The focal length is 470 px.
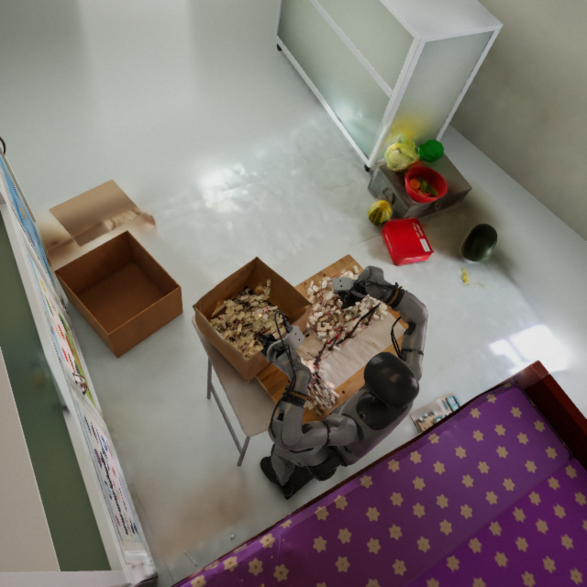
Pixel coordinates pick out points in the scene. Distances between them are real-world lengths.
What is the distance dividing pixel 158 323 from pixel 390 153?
1774 millimetres

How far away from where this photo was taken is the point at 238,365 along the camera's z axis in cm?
148.8

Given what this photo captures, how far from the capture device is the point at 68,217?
107.43 inches

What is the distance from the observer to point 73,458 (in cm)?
124.1

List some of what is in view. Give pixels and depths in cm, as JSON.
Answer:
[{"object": "red tin", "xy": [398, 241], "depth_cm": 295.3}]

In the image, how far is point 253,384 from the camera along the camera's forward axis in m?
1.556

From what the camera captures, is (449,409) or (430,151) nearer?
(449,409)

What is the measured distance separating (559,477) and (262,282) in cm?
146.0

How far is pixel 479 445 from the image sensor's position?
1935 mm

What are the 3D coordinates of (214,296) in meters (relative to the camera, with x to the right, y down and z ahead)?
(-0.260, 0.011, 1.543)

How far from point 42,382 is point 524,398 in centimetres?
189.4

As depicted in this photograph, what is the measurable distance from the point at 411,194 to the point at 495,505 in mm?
1814

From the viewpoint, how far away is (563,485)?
1905mm

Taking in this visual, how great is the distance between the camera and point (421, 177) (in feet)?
9.934

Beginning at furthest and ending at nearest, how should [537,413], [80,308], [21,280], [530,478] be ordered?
[80,308] → [537,413] → [530,478] → [21,280]

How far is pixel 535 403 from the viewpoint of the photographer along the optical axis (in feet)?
6.906

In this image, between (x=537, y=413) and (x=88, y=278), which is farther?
(x=88, y=278)

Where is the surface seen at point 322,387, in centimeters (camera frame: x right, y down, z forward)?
(9.4, 30.7, 153.7)
